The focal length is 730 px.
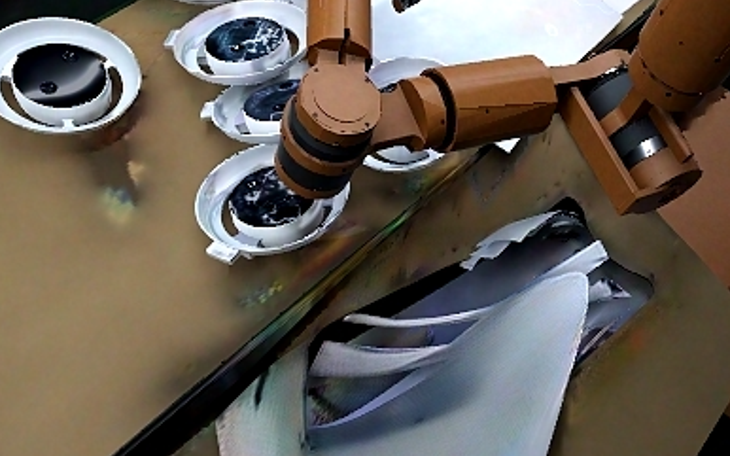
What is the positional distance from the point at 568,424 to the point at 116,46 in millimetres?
623

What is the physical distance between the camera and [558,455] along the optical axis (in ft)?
2.318

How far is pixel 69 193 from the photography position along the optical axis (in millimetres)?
777

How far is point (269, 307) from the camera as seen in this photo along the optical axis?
71.6 centimetres

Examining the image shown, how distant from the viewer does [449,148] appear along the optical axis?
0.632 m

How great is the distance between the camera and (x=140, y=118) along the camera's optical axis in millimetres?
827

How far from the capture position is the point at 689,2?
523 mm

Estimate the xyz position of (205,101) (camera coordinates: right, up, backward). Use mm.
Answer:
(-166, 133, -841)

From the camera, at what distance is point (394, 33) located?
2.894 feet

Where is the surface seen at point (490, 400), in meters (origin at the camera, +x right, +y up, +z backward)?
(0.129, -0.177, -0.721)

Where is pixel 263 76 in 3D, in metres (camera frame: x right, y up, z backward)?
(-0.098, 0.151, -0.787)

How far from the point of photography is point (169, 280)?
0.730 meters

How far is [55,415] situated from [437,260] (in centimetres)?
38.9

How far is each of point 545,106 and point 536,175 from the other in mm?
208

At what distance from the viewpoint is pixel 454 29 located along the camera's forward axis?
0.889 meters
